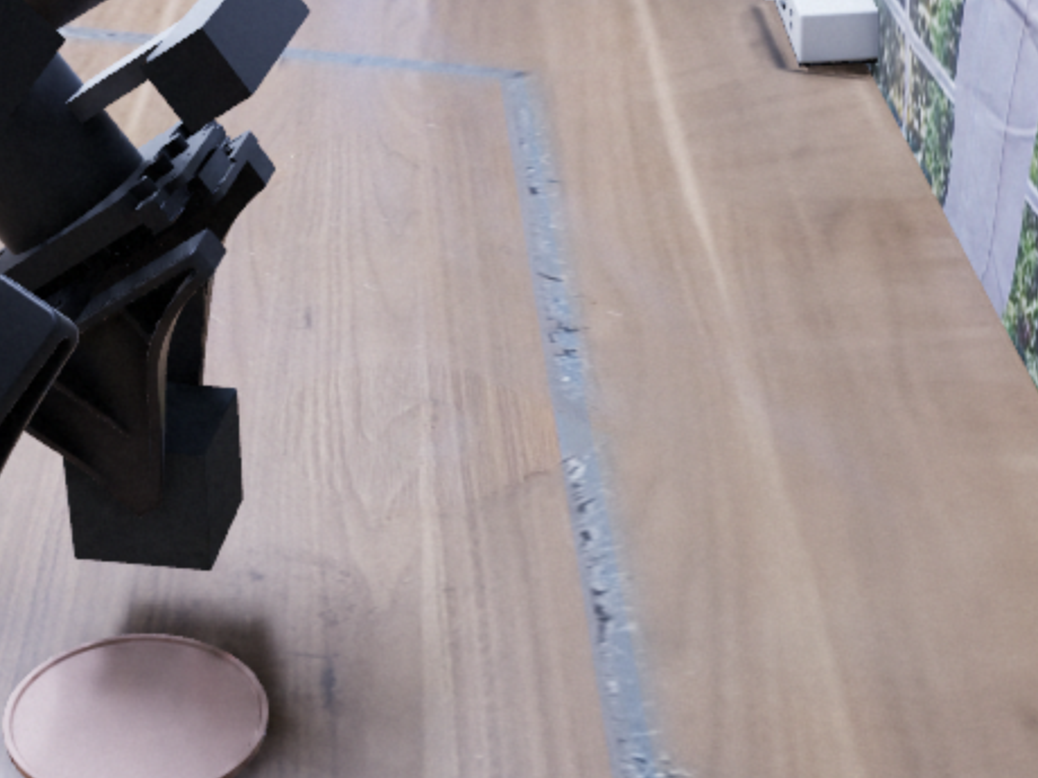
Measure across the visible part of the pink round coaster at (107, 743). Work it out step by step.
Actual span ≈ 9.5 cm
Edge pixels: (2, 722), (268, 722)
Apparent span = 268 − 2 = 266 px
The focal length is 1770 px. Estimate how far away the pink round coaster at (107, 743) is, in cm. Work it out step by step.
Depth = focal length × actual span / apparent span = 1770 × 9.5 / 266 = 63.2 cm
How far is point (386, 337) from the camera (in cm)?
92.2
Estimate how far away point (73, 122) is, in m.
0.595
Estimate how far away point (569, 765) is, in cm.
68.5
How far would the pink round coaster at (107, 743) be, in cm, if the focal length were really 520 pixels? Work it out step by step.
Depth = focal length × actual span / apparent span = 520 × 9.5 / 266 = 18.6 cm
